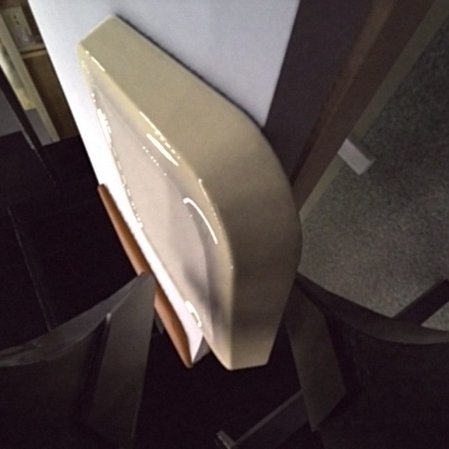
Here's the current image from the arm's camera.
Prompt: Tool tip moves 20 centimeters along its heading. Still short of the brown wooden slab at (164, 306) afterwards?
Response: no

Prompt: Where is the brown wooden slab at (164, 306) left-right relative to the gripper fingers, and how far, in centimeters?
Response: left 8.0 centimeters

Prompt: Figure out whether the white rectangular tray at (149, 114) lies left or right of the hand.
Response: left

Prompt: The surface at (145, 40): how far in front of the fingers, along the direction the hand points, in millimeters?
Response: 43 millimeters

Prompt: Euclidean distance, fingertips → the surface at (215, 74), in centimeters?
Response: 8.4 centimeters

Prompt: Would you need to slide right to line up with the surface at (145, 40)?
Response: no

